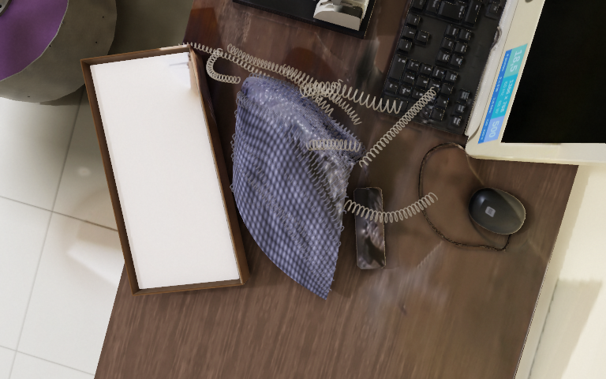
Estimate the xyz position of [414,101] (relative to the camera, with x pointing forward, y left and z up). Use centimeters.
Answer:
(64.0, -16.0, 12.6)

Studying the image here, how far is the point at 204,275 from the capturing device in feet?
2.084

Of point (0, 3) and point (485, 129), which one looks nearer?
point (485, 129)

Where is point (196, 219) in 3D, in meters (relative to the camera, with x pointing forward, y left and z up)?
(0.635, 0.152, -0.043)

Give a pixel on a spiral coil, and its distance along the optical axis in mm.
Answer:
(210, 74), 594 mm

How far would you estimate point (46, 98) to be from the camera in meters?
1.415

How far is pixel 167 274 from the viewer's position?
25.14 inches

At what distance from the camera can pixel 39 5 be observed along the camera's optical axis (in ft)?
3.894

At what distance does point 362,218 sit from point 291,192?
124 millimetres

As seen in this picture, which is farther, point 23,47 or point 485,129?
point 23,47

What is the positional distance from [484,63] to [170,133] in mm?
455

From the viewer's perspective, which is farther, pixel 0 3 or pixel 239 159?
pixel 0 3

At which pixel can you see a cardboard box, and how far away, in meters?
(230,214), 0.631 meters

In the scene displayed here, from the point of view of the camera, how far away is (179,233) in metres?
0.637

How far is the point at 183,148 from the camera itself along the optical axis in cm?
63.4

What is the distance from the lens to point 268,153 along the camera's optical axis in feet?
1.846

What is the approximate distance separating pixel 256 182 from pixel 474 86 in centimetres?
33.8

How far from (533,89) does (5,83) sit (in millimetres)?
1292

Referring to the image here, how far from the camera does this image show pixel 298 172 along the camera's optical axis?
56.1 cm

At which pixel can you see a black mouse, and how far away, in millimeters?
(482, 208), 625 millimeters
